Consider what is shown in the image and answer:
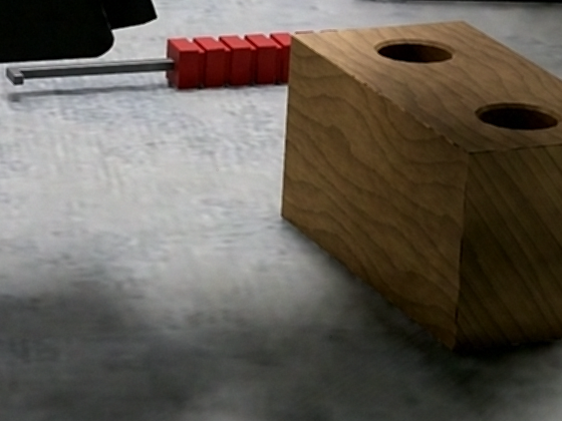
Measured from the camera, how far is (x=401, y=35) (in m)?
0.898

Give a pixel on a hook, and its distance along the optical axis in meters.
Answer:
[207, 62], 1.011 meters

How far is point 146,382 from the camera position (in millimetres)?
799

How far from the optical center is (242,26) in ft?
3.537

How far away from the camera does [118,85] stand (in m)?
1.013

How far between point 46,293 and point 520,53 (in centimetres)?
26.1

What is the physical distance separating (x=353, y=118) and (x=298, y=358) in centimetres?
7.5

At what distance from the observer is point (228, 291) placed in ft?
2.814

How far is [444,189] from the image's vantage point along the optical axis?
82.2 cm

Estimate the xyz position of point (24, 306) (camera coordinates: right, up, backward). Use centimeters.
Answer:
(-6.2, -2.3, -84.1)

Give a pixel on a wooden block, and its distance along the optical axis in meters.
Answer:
[454,234], 0.819 meters

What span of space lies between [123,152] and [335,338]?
0.144 m

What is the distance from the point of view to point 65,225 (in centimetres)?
89.7

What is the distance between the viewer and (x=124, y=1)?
760 mm

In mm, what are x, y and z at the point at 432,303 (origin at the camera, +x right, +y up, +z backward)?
(36, -22, -833)
